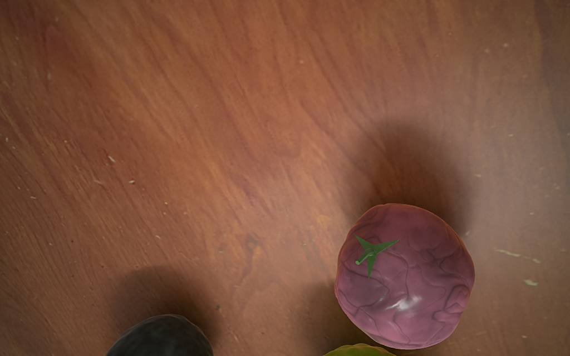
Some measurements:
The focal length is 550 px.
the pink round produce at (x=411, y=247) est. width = 50mm.
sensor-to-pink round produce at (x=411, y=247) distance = 193mm.
